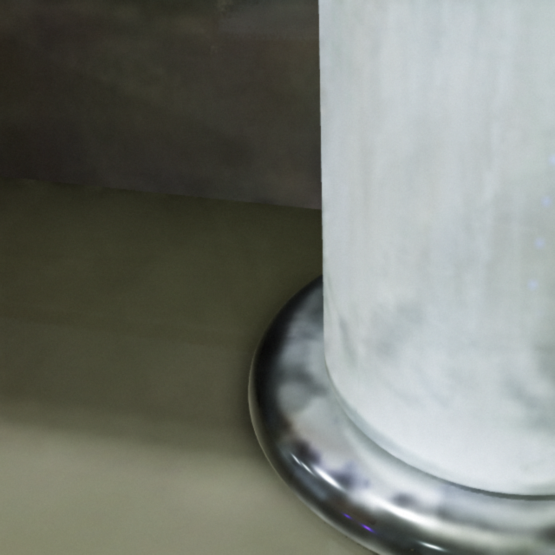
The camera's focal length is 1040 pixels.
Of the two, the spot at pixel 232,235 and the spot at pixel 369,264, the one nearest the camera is the spot at pixel 369,264.
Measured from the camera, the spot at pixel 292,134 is 464 millimetres away.
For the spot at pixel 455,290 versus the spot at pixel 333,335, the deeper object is the spot at pixel 333,335.
